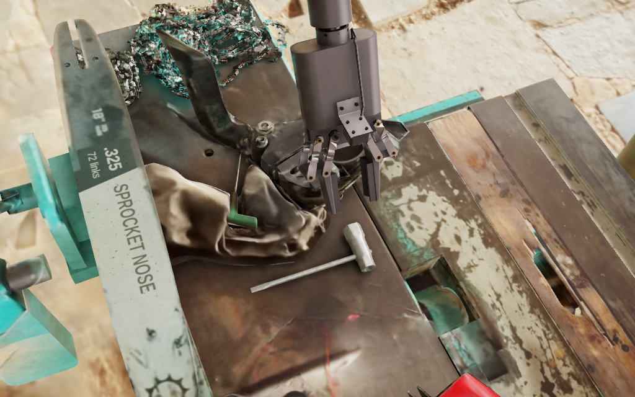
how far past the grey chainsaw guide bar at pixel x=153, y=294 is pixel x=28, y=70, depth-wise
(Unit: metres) 1.463 m
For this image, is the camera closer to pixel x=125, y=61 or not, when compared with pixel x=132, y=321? no
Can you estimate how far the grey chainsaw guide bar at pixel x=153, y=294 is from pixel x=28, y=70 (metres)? 1.708 m
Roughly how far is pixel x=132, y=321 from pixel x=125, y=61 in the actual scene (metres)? 0.487 m
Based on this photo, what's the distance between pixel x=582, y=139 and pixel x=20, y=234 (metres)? 1.479 m
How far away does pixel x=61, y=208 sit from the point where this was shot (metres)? 0.810 m
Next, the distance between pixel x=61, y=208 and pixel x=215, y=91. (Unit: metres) 0.242 m
